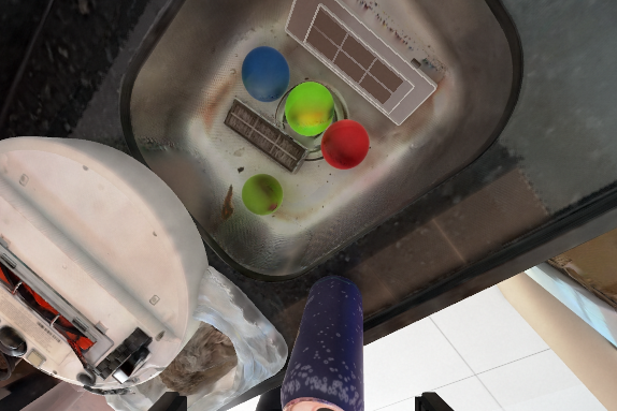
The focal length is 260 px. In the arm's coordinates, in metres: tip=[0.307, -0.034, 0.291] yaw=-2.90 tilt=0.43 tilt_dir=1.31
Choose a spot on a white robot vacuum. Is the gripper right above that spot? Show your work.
White robot vacuum: pixel (73, 200)
Spot straight below the gripper: (345, 194)
Gap right in the image ≈ -0.299 m
Gap up in the image ≈ 0.023 m (measured parallel to the ground, though from here the point appears below the landing spot)
Image right, in the arm's axes = (cos(yaw), sin(yaw)) = (cos(-2.90), sin(-2.90)) = (-0.971, -0.239)
Image up, in the arm's axes = (-sin(yaw), cos(yaw)) = (0.239, -0.971)
Move = gap right × image right + gap up × image up = -0.299 × (-0.971, -0.239) + 0.023 × (0.239, -0.971) = (0.296, 0.049) m
New position = tip + move = (0.307, -0.034) + (0.296, 0.049) = (0.603, 0.015) m
Distance to move = √(0.296² + 0.049²) = 0.300 m
Lined up (within 0.02 m)? 0.300 ≥ 0.02, so no
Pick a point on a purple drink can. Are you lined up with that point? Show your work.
Purple drink can: pixel (336, 379)
Spot straight below the gripper: (345, 194)
Gap right in the image ≈ 0.011 m (measured parallel to the ground, though from here the point appears left of the landing spot)
Gap up in the image ≈ -0.077 m
Image right, in the arm's axes = (cos(yaw), sin(yaw)) = (cos(-2.90), sin(-2.90)) = (-0.971, -0.239)
Image up, in the arm's axes = (-sin(yaw), cos(yaw)) = (0.239, -0.971)
Move = gap right × image right + gap up × image up = 0.011 × (-0.971, -0.239) + (-0.077) × (0.239, -0.971) = (-0.029, 0.072) m
New position = tip + move = (0.307, -0.034) + (-0.029, 0.072) = (0.278, 0.038) m
Distance to move = √((-0.029)² + 0.072²) = 0.078 m
Lined up (within 0.02 m)? 0.078 ≥ 0.02, so no
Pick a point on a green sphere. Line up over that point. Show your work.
Green sphere: pixel (268, 200)
Spot straight below the gripper: (345, 194)
Gap right in the image ≈ -0.117 m
Gap up in the image ≈ -0.002 m
Image right, in the arm's axes = (cos(yaw), sin(yaw)) = (cos(-2.90), sin(-2.90)) = (-0.971, -0.239)
Image up, in the arm's axes = (-sin(yaw), cos(yaw)) = (0.239, -0.971)
Move = gap right × image right + gap up × image up = -0.117 × (-0.971, -0.239) + (-0.002) × (0.239, -0.971) = (0.113, 0.030) m
New position = tip + move = (0.307, -0.034) + (0.113, 0.030) = (0.420, -0.004) m
Distance to move = √(0.113² + 0.030²) = 0.117 m
Lined up already (within 0.02 m)? 0.117 ≥ 0.02, so no
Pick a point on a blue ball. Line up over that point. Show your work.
Blue ball: pixel (275, 79)
Spot straight below the gripper: (345, 194)
Gap right in the image ≈ -0.102 m
Gap up in the image ≈ 0.164 m
Image right, in the arm's axes = (cos(yaw), sin(yaw)) = (cos(-2.90), sin(-2.90)) = (-0.971, -0.239)
Image up, in the arm's axes = (-sin(yaw), cos(yaw)) = (0.239, -0.971)
Move = gap right × image right + gap up × image up = -0.102 × (-0.971, -0.239) + 0.164 × (0.239, -0.971) = (0.138, -0.135) m
New position = tip + move = (0.307, -0.034) + (0.138, -0.135) = (0.445, -0.169) m
Distance to move = √(0.138² + (-0.135)²) = 0.193 m
Lined up already (within 0.02 m)? 0.193 ≥ 0.02, so no
